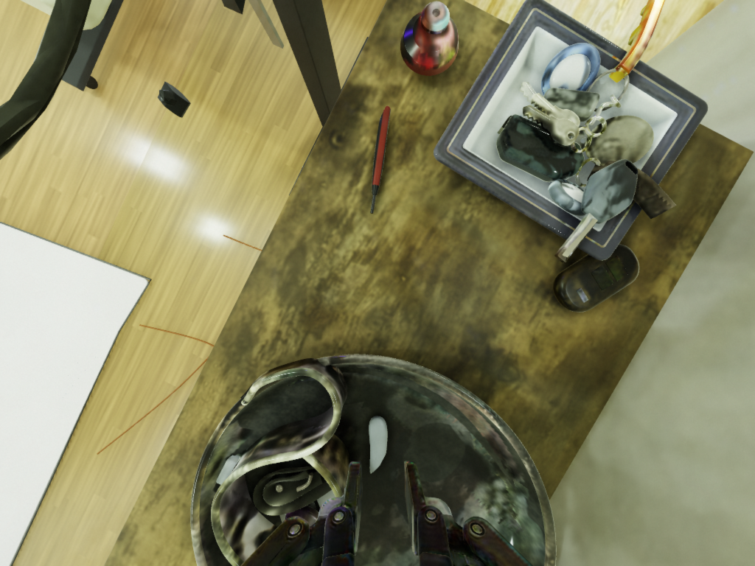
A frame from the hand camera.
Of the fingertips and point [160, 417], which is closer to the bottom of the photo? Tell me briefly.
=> The fingertips are nearer the bottom of the photo than point [160, 417].
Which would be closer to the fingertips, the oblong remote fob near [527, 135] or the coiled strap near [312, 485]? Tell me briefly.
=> The coiled strap is nearest.
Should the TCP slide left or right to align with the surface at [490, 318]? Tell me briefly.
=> It's right for the surface at [490, 318].
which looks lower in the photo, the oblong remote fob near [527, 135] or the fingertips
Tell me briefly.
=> In the photo, the fingertips appear lower than the oblong remote fob near [527, 135].
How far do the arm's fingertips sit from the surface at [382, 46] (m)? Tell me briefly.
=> Estimated at 0.340 metres.
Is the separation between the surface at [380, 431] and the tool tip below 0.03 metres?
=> No
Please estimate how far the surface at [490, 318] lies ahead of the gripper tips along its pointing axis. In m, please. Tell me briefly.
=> 0.051 metres from the fingertips.
